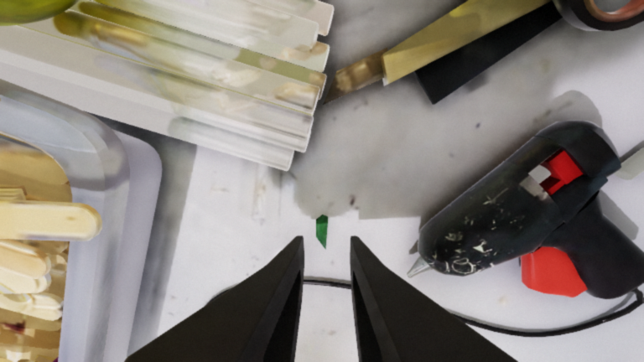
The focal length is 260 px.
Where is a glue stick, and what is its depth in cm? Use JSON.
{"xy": [160, 47], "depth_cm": 9.6}
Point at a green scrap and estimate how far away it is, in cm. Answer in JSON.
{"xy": [321, 220], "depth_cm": 13.2}
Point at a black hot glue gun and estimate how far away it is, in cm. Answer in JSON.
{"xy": [513, 213], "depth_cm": 10.7}
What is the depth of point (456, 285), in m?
0.141
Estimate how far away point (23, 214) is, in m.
0.061
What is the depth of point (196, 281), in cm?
14.7
